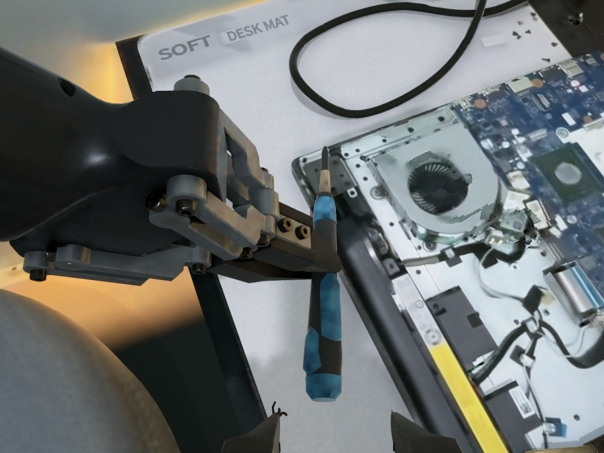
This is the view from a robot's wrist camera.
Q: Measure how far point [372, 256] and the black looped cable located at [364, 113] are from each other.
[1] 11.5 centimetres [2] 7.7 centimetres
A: 1
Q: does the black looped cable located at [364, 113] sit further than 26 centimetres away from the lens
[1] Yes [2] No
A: 1
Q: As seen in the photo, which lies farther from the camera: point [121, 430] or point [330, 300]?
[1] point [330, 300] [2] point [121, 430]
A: 2
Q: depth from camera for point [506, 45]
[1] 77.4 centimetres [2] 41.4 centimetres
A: 2
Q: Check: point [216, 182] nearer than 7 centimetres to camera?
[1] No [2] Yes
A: 1
